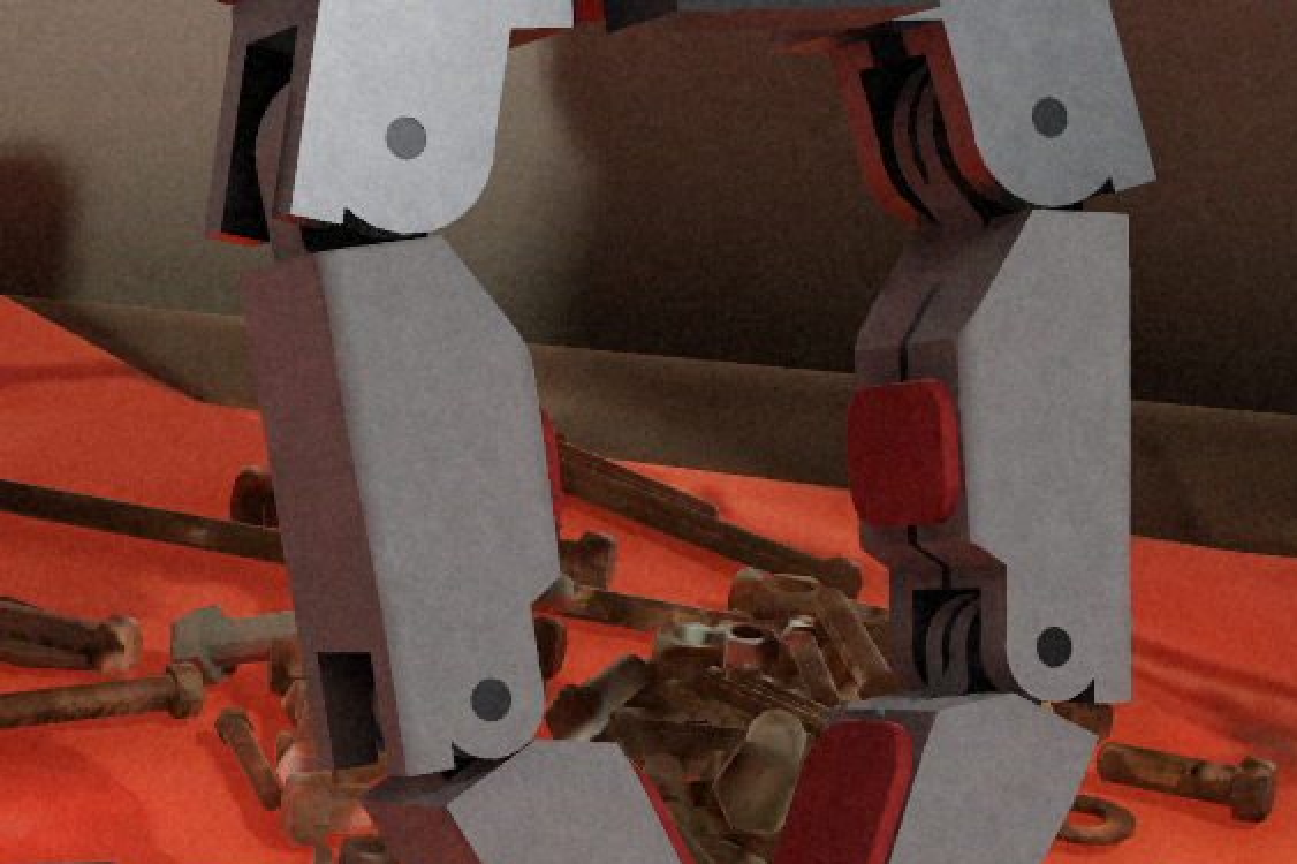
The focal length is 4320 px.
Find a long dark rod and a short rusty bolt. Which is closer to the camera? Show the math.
Long dark rod: at (65, 501), depth ≈ 82.1 cm
Short rusty bolt: at (1252, 779), depth ≈ 74.1 cm
Depths: 74.1 < 82.1
Answer: short rusty bolt
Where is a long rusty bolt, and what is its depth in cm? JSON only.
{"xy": [72, 701], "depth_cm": 73.2}
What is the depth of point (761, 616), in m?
0.794
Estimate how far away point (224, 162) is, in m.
0.609
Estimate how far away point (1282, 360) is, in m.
0.975
